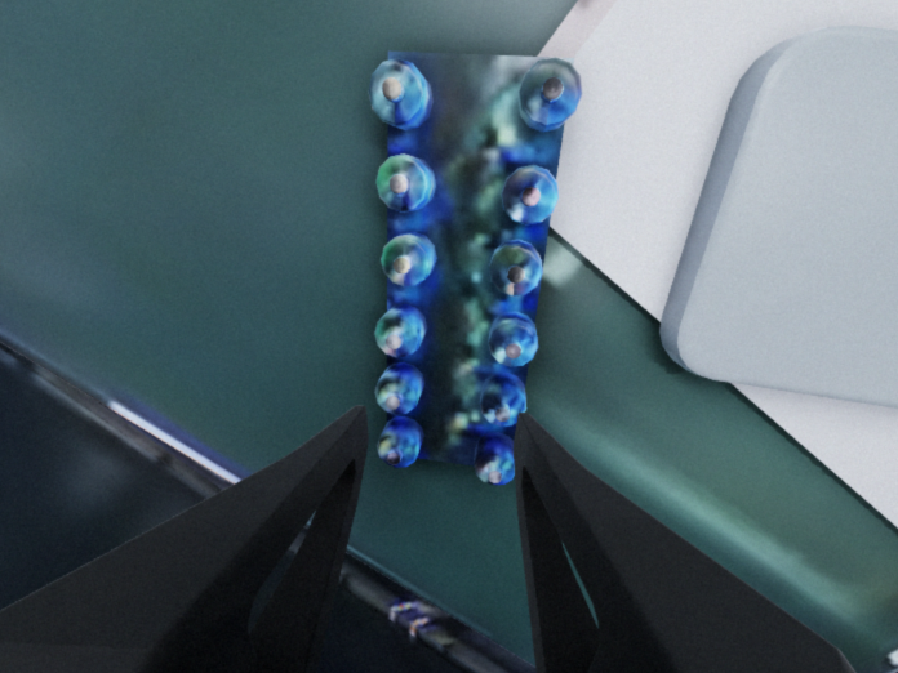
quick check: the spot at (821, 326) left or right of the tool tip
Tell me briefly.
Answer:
The spot at (821, 326) lies to the gripper's right.
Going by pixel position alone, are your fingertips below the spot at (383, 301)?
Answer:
Yes.
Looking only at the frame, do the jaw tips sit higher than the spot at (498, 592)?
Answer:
Yes.
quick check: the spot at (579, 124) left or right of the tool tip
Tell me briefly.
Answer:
The spot at (579, 124) lies to the gripper's right.
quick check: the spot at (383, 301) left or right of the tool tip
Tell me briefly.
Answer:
The spot at (383, 301) lies to the gripper's left.
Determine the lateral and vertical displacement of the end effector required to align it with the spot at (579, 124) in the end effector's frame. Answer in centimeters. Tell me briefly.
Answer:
You'd move 4.7cm to the right and 7.7cm up.
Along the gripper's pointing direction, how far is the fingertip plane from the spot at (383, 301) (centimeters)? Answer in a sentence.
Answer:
Projected onto the approach axis, the distance from the fingertips to the spot at (383, 301) comes to 7.2cm.
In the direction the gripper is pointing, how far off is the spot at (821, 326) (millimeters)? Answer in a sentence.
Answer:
Projected onto the approach axis, the distance from the fingertips to the spot at (821, 326) comes to 39mm.
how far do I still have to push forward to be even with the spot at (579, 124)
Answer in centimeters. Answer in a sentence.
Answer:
Along the tool axis, the spot at (579, 124) sits beyond the tool tip by 7.1cm.
